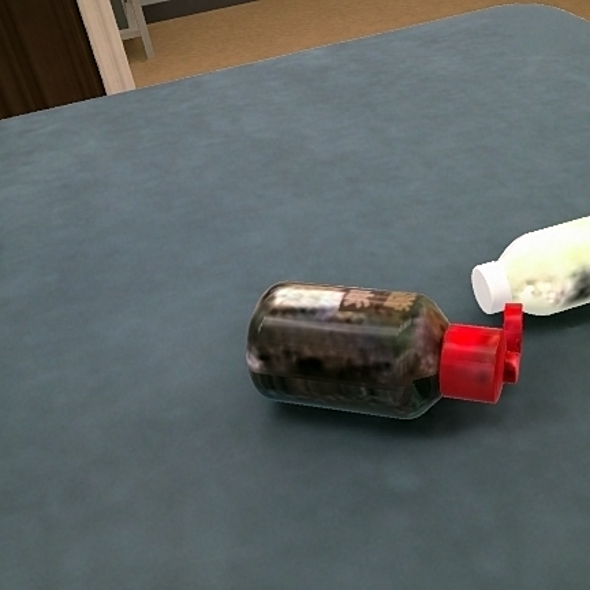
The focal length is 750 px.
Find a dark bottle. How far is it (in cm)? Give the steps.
Location: (411, 373)
Endpoints: (247, 339), (518, 367)
Size in pixels = √((518 - 247)² + (367 - 339)²) = 272 px
Real size ≈ 10.4 cm
Depth = focal length × real size / size in pixels = 750 × 10.4 / 272 = 28.7 cm
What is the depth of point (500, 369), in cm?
28.1
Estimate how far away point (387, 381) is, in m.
0.279
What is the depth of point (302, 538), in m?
0.267
